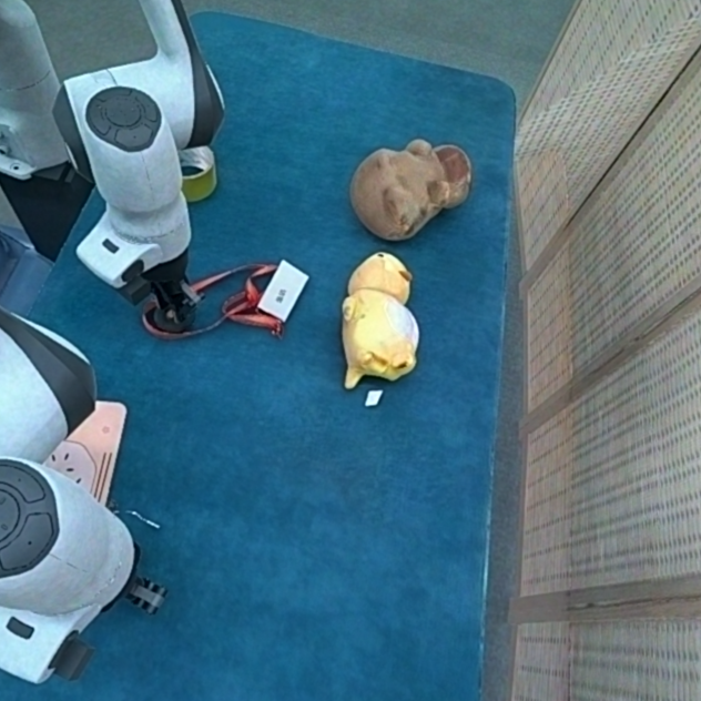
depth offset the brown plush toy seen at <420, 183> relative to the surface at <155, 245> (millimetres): 269
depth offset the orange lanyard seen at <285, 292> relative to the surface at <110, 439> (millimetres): 137
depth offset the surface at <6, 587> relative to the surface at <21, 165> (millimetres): -620
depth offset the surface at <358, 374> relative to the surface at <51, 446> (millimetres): 413
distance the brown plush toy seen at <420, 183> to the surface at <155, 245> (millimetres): 452
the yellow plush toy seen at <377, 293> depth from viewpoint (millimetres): 821
